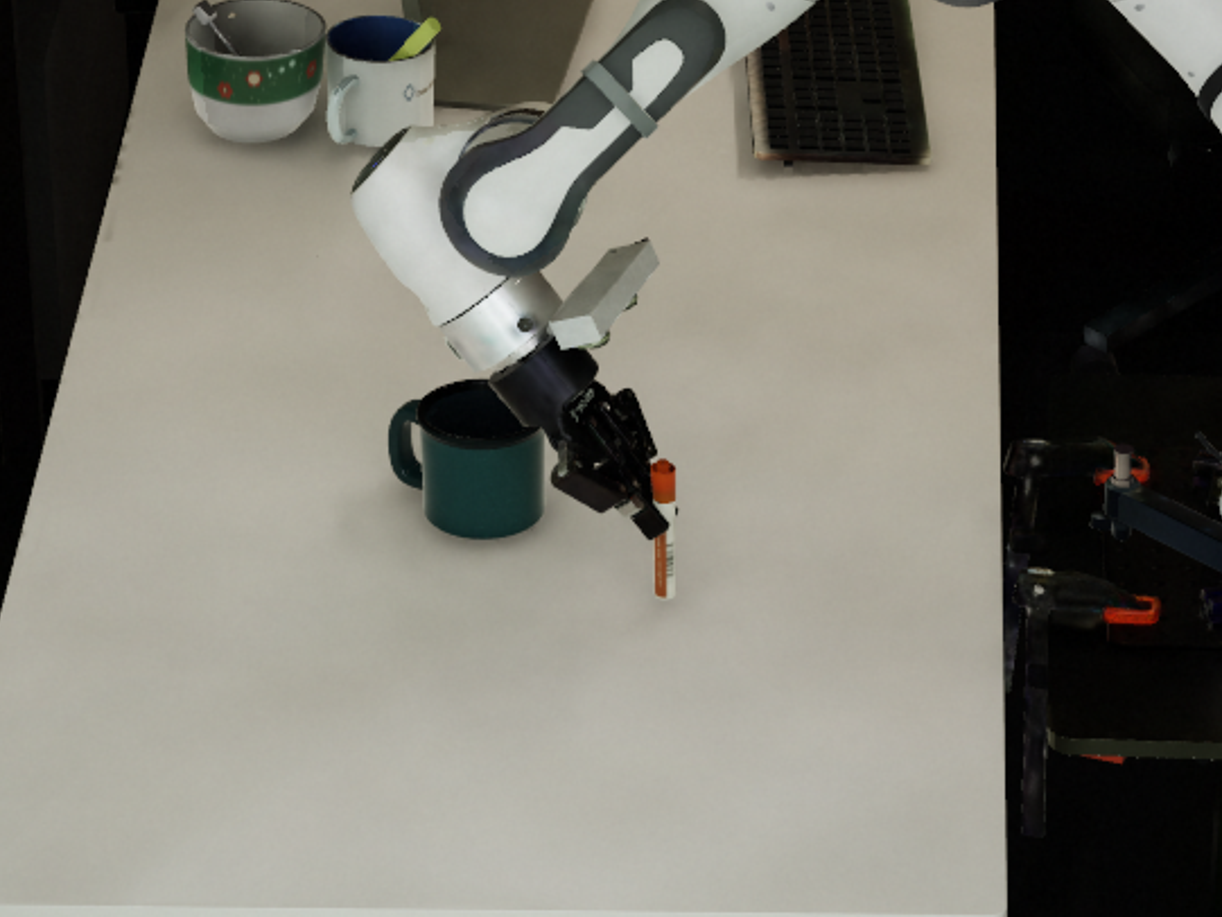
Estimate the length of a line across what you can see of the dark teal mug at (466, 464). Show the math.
Actual size: about 13.3 cm
Edge pixels: (466, 379), (466, 536)
Size in pixels = 536 - 379 = 157 px
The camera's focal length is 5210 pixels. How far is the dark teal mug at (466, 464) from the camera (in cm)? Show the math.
Distance from the camera = focal length * actual size / size in pixels = 5210 * 13.3 / 157 = 441.4 cm
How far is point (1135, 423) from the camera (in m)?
4.298
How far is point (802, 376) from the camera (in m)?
4.413
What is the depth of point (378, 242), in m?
3.963
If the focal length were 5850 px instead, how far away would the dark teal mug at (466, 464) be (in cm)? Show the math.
Distance from the camera = focal length * actual size / size in pixels = 5850 * 13.3 / 157 = 495.6 cm
